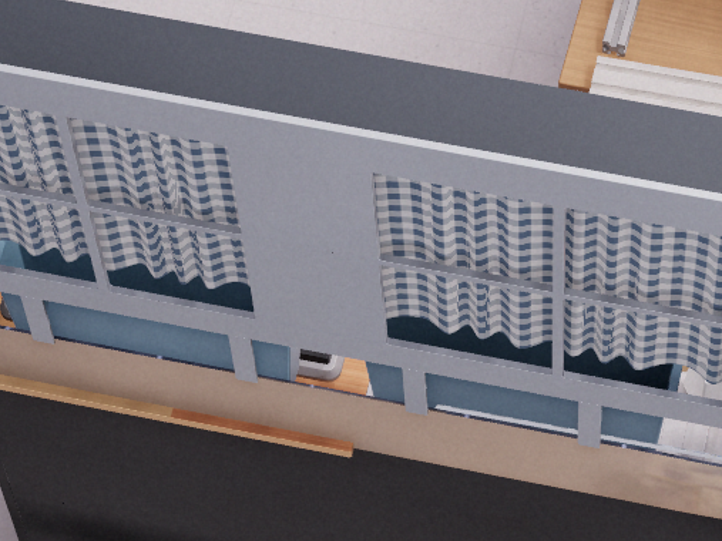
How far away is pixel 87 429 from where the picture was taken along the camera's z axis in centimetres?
294.1

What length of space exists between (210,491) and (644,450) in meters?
0.459

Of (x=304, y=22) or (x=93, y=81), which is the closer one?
(x=93, y=81)

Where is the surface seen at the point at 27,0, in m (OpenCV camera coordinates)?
(-0.235, -0.190, 2.426)

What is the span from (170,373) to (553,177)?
55.0 centimetres

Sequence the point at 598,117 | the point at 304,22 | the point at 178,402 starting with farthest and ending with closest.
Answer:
the point at 304,22
the point at 178,402
the point at 598,117

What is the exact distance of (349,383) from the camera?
285.8cm

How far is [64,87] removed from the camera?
7.867ft

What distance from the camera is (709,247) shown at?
2423 mm

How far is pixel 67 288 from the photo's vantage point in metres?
2.690

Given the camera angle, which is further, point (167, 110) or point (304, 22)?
point (304, 22)

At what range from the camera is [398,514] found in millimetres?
2950

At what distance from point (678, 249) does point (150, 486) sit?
0.740m

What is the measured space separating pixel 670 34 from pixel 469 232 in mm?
587

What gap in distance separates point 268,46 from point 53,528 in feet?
2.925

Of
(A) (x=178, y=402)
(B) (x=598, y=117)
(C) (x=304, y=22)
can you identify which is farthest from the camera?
(C) (x=304, y=22)

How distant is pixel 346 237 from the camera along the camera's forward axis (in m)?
2.501

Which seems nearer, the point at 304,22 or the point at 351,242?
the point at 351,242

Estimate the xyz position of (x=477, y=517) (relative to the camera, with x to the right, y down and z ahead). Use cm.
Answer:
(9.9, 20.9, 291.5)

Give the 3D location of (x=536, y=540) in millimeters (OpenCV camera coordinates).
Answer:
(149, 230, 2930)

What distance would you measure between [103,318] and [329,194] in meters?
0.356

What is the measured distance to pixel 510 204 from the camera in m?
2.430

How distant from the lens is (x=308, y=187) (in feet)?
8.025
